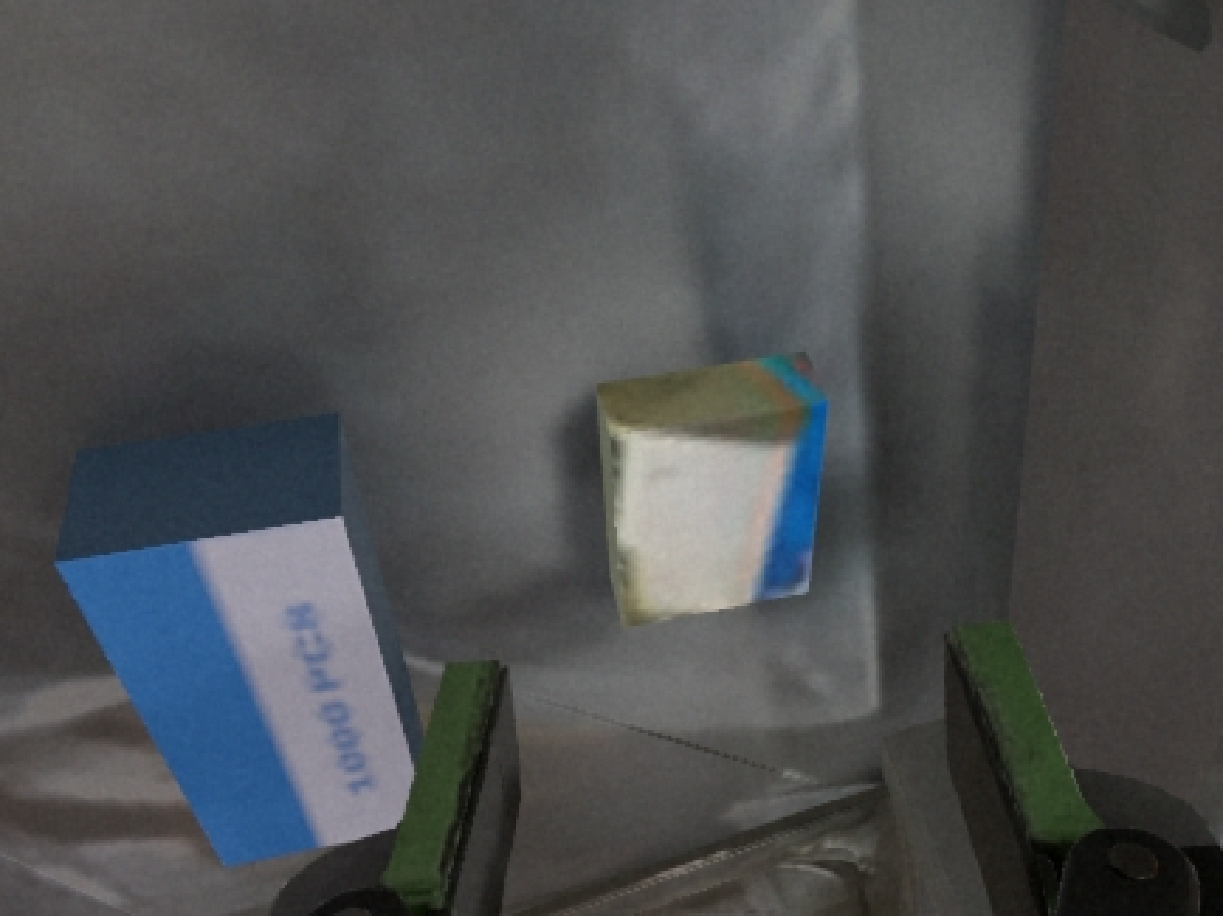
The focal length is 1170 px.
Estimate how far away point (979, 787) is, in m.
0.135
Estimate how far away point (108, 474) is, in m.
0.168
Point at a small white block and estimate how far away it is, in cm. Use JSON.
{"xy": [688, 534], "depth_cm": 19.7}
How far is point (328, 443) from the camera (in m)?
0.174
